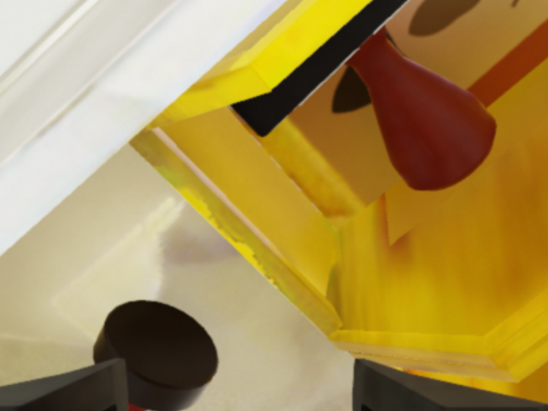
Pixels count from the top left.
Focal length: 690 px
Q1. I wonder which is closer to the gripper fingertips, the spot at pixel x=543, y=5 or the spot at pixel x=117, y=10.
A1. the spot at pixel x=117, y=10

